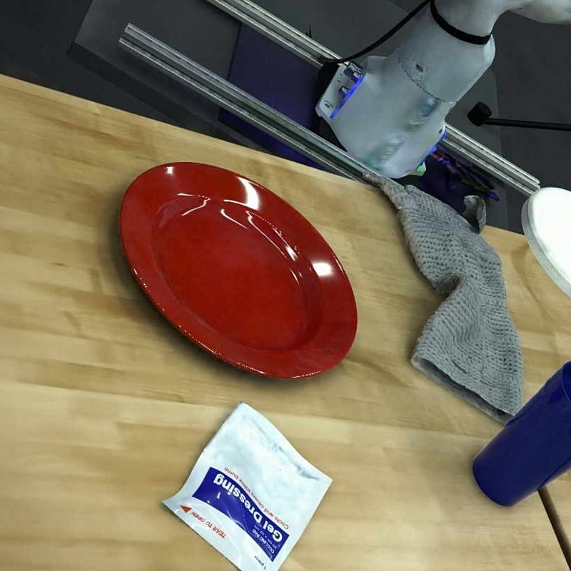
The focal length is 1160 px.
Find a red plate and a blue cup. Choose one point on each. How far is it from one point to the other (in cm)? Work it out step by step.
Red plate: at (223, 275), depth: about 111.3 cm
Blue cup: at (526, 456), depth: about 111.4 cm
Offset across the image: about 33.9 cm
Depth offset = 111.4 - 111.3 = 0.1 cm
Straight-line distance = sqrt(offset across the image^2 + depth offset^2) = sqrt(33.9^2 + 0.1^2) = 33.9 cm
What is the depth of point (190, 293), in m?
1.071
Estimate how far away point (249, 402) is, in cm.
103.3
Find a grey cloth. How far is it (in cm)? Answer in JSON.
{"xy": [482, 362], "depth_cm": 127.8}
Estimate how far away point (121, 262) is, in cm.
104.6
